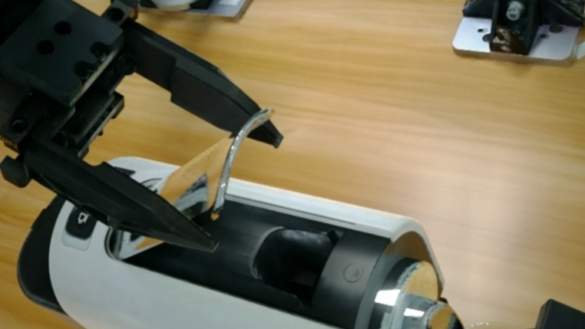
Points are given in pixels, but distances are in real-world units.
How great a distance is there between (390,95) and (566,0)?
18.3cm

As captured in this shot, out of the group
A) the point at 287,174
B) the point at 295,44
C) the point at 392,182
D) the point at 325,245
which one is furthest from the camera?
the point at 295,44

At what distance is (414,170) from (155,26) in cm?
39.7

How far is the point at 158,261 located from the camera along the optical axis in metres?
0.378

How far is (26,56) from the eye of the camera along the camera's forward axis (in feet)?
0.884

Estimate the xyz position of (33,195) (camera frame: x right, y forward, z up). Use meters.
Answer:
(-0.265, 0.762, -0.031)

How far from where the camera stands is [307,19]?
78.0 centimetres

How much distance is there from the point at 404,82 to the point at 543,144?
14.9cm

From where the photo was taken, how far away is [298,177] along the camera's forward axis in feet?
2.158

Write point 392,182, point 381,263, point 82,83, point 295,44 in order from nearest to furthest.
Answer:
1. point 82,83
2. point 381,263
3. point 392,182
4. point 295,44

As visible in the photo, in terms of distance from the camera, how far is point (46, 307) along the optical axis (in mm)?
449

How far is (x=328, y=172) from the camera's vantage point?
649 mm

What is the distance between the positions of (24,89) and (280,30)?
1.716 ft

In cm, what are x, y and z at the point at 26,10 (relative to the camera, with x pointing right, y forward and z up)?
(-10.2, 28.4, 5.9)

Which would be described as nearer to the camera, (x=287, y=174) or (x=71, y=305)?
(x=71, y=305)

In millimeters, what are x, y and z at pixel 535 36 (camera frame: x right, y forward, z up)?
(219, 646, 116)

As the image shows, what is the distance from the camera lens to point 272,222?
1.197ft

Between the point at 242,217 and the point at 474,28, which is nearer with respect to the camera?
the point at 242,217

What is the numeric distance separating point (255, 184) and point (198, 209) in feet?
0.401

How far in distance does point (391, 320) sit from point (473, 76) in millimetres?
380

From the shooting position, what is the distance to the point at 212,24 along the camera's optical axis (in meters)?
0.829

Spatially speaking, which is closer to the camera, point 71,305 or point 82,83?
point 82,83

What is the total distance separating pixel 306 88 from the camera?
2.361 ft
